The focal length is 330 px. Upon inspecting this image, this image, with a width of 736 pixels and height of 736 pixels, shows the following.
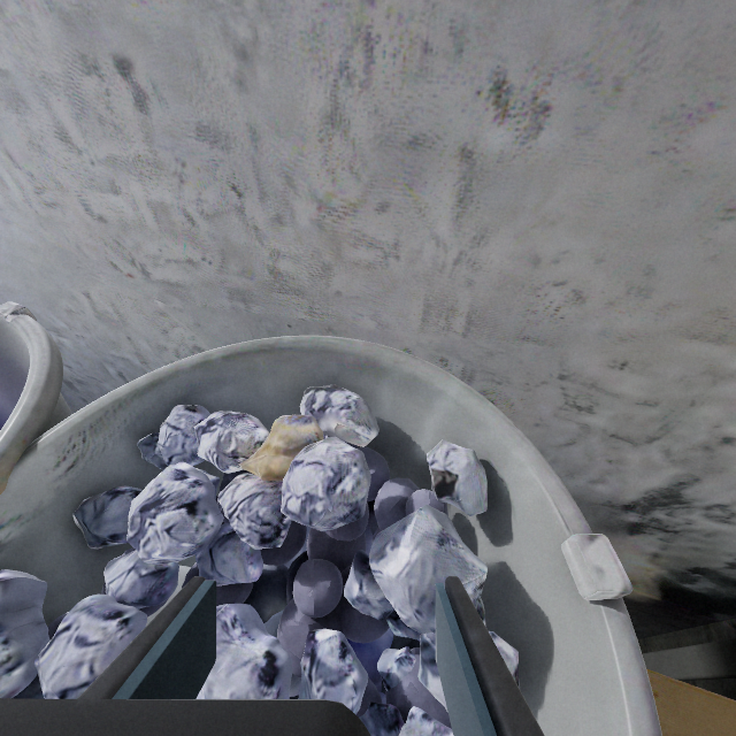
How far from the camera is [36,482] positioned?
0.599 feet

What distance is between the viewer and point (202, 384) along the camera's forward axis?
9.51 inches

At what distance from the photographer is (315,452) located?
0.500 ft

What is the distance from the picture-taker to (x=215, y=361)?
23.8 cm

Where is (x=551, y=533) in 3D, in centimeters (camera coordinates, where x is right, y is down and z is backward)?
(9.0, 8.1, -16.1)

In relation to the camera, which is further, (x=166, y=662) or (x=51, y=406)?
(x=51, y=406)

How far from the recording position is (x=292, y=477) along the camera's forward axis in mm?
152

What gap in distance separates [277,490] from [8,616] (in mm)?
117

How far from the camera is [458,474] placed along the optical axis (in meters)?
0.181

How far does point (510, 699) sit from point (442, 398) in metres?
0.174

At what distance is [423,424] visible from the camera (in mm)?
242

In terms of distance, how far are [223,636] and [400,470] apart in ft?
0.536

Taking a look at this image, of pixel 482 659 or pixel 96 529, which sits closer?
pixel 482 659

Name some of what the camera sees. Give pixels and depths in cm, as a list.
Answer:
- paper ball (309, 498): 14.2 cm

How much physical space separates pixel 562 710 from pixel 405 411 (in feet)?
0.539

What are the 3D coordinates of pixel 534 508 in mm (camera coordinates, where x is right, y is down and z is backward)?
(87, 74, -173)

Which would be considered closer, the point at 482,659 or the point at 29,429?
the point at 482,659

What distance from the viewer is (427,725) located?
0.443ft
